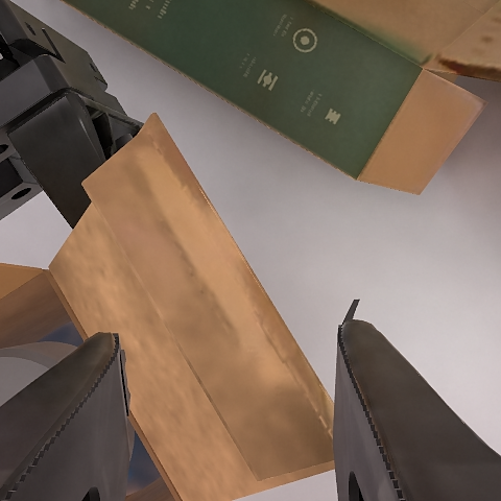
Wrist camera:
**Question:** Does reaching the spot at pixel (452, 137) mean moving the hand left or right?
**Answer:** right

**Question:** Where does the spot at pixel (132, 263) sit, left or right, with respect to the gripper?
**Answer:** left

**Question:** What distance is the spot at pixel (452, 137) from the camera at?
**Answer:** around 308 mm

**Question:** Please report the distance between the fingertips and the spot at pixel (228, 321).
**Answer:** around 8 mm

